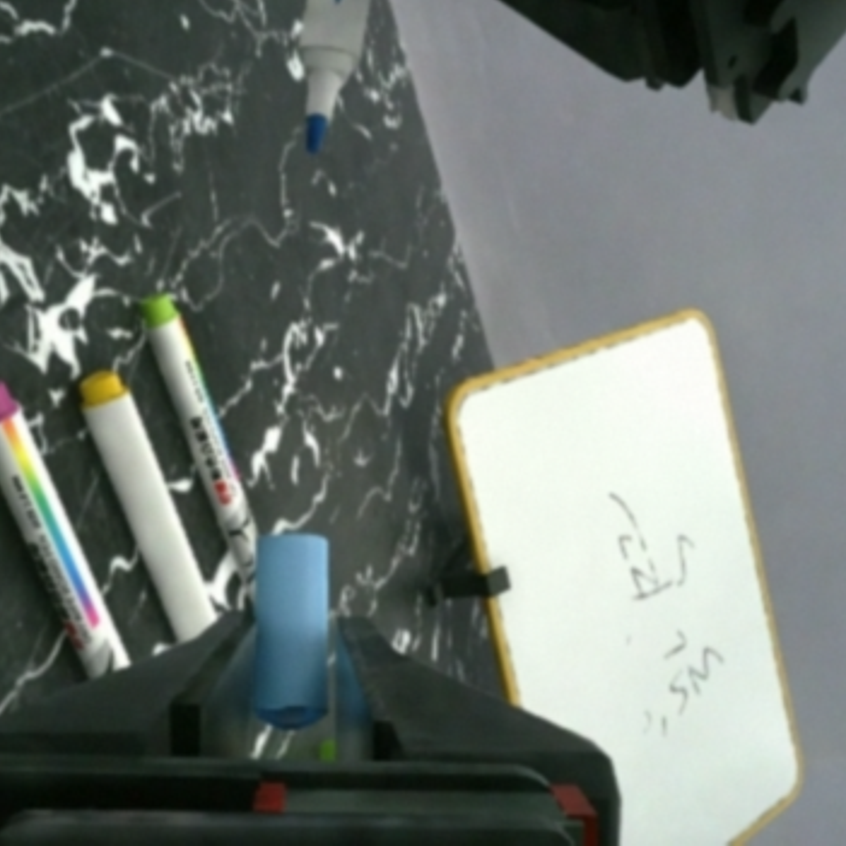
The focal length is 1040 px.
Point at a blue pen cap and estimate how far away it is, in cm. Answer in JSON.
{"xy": [285, 700], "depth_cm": 16.1}
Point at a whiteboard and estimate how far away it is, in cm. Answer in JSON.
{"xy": [661, 651], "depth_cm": 56.3}
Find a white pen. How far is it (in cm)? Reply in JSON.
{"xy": [186, 611], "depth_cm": 29.0}
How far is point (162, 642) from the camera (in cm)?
29.0
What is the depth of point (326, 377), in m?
0.432
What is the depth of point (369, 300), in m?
0.498
